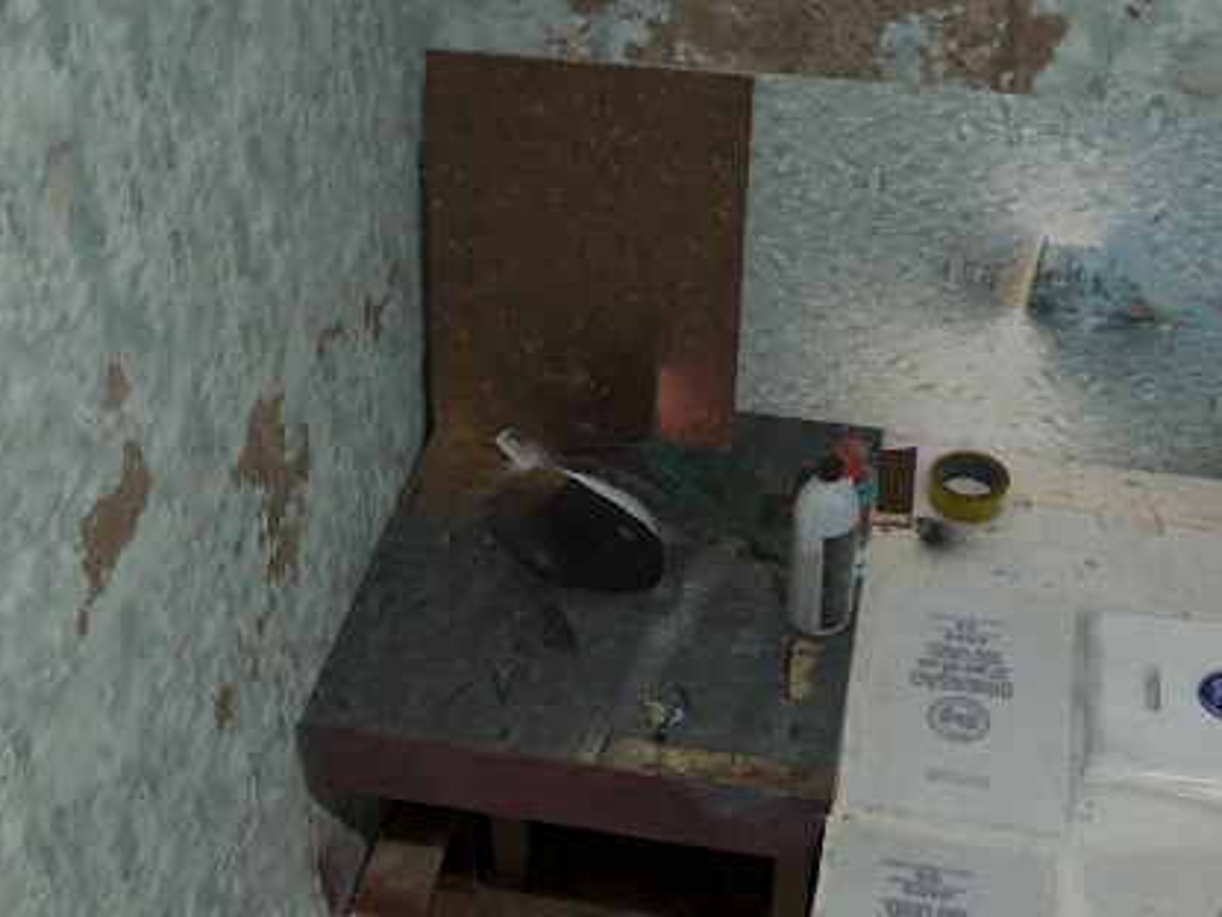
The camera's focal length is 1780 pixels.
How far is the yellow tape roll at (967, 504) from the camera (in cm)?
262.7
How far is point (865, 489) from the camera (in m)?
2.440
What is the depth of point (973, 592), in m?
2.567
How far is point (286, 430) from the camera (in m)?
2.277
